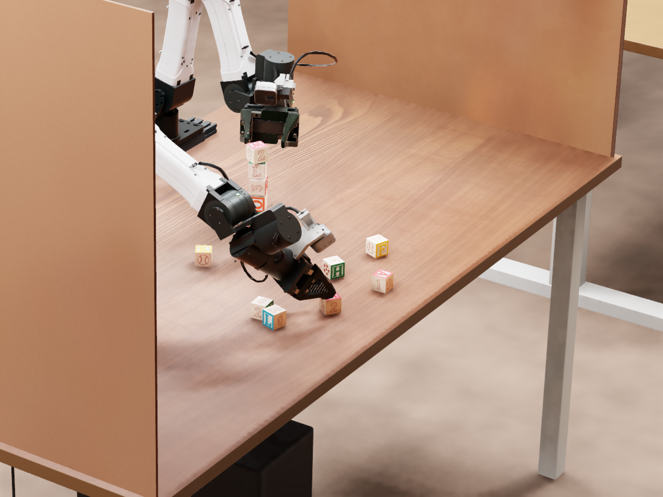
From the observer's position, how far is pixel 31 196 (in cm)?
365.7

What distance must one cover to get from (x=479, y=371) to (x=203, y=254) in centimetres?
135.3

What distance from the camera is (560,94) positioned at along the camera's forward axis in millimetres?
4947

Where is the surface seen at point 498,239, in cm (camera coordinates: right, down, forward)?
(31.2, -1.6, 459.0)

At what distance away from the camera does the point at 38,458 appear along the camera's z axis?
3858mm

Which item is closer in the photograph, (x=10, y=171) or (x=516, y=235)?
(x=10, y=171)

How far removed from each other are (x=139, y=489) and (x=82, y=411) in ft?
0.488

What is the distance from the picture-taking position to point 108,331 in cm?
367.4

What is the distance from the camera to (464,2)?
16.372ft

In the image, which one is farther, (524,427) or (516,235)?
(524,427)

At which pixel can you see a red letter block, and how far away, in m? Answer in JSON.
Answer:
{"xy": [259, 149], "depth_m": 4.396}

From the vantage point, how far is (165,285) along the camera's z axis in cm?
439.2

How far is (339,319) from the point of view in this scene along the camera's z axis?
429.4 centimetres

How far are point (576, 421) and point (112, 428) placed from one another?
1.920 m

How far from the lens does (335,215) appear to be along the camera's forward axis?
183.75 inches

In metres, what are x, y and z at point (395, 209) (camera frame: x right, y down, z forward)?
(0.124, -0.074, 4.694)

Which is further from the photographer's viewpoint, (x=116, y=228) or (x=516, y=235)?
(x=516, y=235)

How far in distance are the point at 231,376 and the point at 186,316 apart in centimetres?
22.5

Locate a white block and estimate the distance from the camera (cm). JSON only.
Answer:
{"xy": [336, 266], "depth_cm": 441.6}
